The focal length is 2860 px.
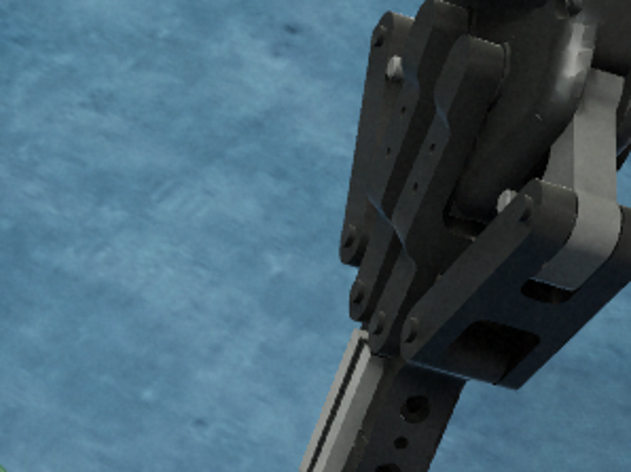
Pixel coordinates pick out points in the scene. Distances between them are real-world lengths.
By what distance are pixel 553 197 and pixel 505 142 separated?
0.030m

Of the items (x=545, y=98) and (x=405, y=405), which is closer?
(x=545, y=98)

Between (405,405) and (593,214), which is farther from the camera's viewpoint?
(405,405)

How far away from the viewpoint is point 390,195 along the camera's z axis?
1.929 ft

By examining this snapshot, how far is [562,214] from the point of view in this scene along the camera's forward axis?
0.525 m

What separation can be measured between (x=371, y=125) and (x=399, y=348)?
6.2 cm

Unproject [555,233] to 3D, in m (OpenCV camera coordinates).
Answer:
(0.044, 0.000, 0.525)

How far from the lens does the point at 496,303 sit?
0.545m

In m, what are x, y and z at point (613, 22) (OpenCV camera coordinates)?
(0.056, -0.040, 0.539)

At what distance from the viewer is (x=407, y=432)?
58.7 cm

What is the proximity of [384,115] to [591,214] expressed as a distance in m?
0.101

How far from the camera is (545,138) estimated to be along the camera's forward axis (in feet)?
1.785

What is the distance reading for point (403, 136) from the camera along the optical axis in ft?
1.922

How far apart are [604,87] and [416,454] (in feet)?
0.304

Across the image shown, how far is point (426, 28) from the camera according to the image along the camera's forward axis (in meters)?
0.583

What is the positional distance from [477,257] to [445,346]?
22 millimetres

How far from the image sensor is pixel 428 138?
57.2 cm

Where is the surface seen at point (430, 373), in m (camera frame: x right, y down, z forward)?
(0.023, 0.028, 0.581)

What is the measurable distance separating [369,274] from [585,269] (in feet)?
0.244

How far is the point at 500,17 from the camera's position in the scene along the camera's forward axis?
1.871 feet
